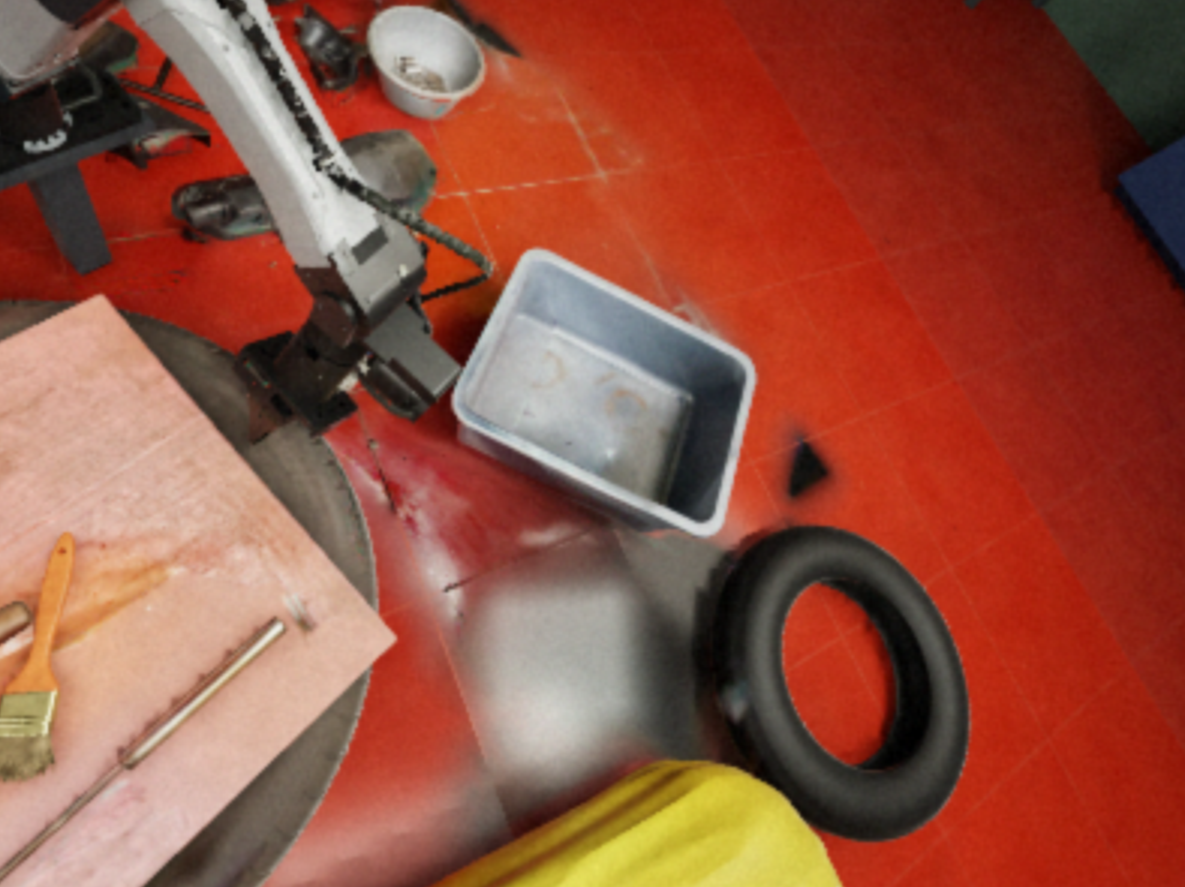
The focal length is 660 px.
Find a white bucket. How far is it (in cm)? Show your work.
Position in the image: (458, 67)
Endpoints: (376, 15), (459, 98)
Span in pixels = √((459 − 376)² + (98 − 15)²) = 117 px
Actual span ≈ 19.8 cm
Depth = focal length × actual span ÷ span in pixels = 660 × 19.8 ÷ 117 = 111.7 cm
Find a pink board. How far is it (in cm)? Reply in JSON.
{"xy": [136, 596], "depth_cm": 55.7}
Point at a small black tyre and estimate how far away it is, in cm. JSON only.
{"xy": [756, 581], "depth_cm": 92.8}
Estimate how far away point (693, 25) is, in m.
1.534
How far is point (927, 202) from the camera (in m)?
1.575
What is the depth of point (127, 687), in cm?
53.3
